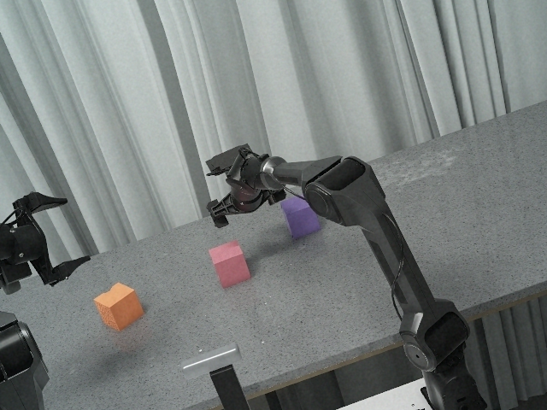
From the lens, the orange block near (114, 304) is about 1.76 m away.
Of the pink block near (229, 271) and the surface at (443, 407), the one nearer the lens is the surface at (443, 407).
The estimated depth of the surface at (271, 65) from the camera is 1.99 m.
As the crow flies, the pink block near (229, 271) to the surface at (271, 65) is 0.48 m.
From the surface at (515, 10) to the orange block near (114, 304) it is 1.08 m.
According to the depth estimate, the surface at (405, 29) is 2.02 m from the camera.
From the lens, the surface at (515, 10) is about 2.04 m away.
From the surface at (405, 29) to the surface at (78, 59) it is 0.71 m.
